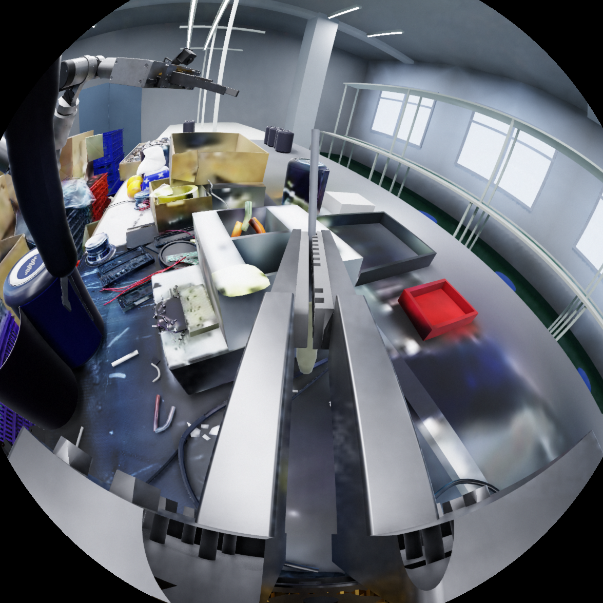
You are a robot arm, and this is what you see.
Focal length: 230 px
Q1. Camera-to-pixel [446, 446] range? Use a full sentence.
A1. In camera coordinates, pixel [446, 446] has a depth of 23.6 centimeters.

Q2. Camera-to-small rectangular block near [201, 323] range? Use a full sentence.
A2. In camera coordinates, the small rectangular block near [201, 323] has a depth of 21.6 centimeters.

Q3. Camera-to-black tool handle near [60, 253] range? Use a full sentence.
A3. In camera coordinates, the black tool handle near [60, 253] has a depth of 11.6 centimeters.

Q4. Camera-to-pixel [76, 306] range? Use a full sentence.
A4. In camera coordinates, pixel [76, 306] has a depth of 19.1 centimeters.

Q5. Camera-to-loudspeaker near [100, 254] range? Use a full sentence.
A5. In camera coordinates, the loudspeaker near [100, 254] has a depth of 35.9 centimeters.

